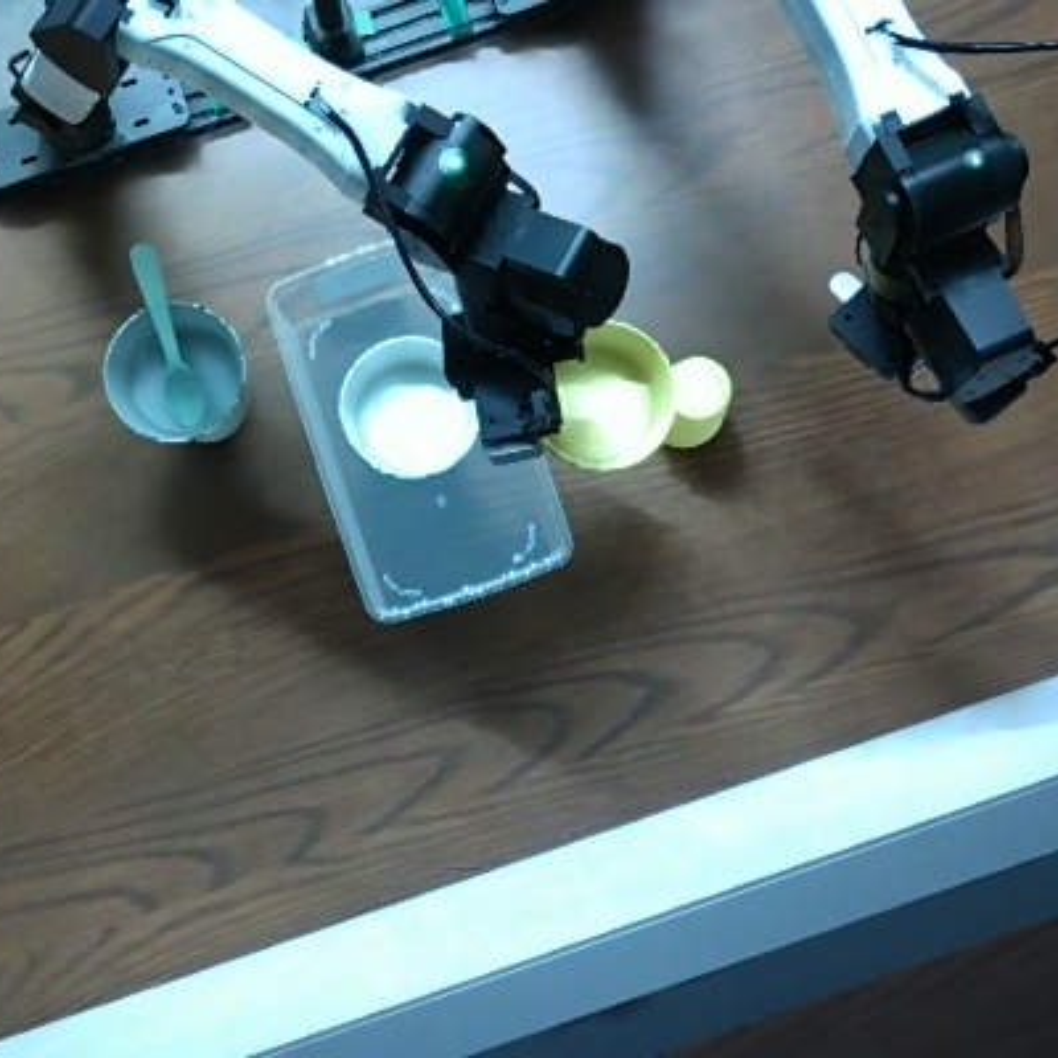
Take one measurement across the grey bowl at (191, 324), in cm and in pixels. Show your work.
Real size ≈ 11.9 cm
Edge pixels: (103, 371), (245, 371)
Size in pixels = 245 - 103 = 142 px
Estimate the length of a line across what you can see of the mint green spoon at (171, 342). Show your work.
Real size ≈ 15.6 cm
Edge pixels: (147, 246), (192, 425)
Size in pixels = √((192 - 147)² + (425 - 246)²) = 185 px
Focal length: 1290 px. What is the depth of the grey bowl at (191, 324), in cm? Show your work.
Depth = focal length · real size / size in pixels = 1290 · 11.9 / 142 = 108.1 cm
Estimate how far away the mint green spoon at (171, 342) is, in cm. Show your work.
Depth = focal length · real size / size in pixels = 1290 · 15.6 / 185 = 108.8 cm
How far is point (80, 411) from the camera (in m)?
1.217
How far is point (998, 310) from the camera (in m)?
0.768
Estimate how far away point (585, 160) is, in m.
1.228
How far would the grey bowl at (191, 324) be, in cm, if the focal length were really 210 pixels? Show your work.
Depth = focal length · real size / size in pixels = 210 · 11.9 / 142 = 17.6 cm
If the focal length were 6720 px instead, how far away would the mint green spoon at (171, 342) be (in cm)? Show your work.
Depth = focal length · real size / size in pixels = 6720 · 15.6 / 185 = 566.7 cm
